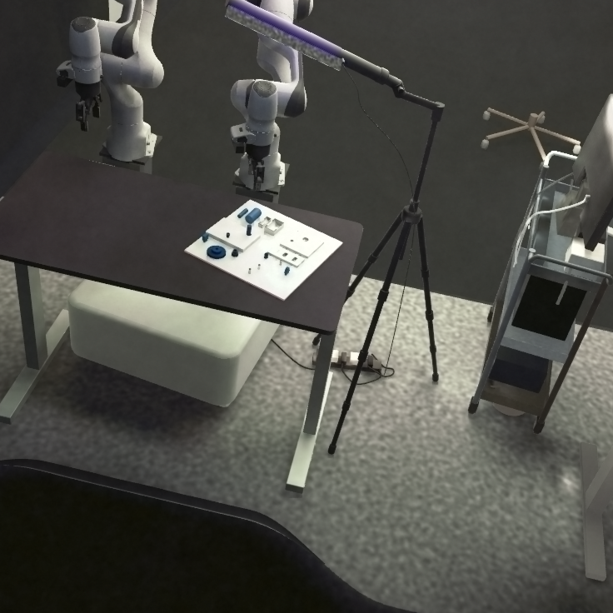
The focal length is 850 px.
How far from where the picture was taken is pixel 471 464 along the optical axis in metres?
3.359

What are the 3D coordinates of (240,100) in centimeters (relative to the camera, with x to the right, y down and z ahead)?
(-22.4, -69.8, 289.1)

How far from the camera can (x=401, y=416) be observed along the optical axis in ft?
11.492

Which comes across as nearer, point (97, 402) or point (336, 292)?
point (336, 292)

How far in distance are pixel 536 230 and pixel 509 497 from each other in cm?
103.6

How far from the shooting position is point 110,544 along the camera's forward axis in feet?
9.548

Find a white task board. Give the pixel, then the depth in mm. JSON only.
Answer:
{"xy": [304, 255], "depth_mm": 2831}

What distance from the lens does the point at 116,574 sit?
2831mm

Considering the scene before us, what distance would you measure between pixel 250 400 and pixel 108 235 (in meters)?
0.998

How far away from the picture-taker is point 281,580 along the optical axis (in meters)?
2.883

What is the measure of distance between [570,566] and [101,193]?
2141 millimetres

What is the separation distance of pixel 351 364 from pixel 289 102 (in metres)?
1.406

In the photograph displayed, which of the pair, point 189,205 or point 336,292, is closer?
point 336,292

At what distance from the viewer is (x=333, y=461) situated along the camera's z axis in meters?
3.286

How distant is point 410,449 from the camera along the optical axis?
3.378 metres

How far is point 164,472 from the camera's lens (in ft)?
10.351

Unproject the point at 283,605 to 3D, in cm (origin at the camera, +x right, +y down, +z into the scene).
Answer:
(-7.5, 98.8, 281.4)

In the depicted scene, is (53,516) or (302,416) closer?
(53,516)

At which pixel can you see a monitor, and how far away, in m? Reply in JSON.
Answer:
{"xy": [611, 162], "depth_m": 2.963}

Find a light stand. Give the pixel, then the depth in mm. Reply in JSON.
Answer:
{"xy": [327, 50], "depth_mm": 2502}

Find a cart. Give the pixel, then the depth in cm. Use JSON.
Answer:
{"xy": [553, 291], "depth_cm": 319.9}
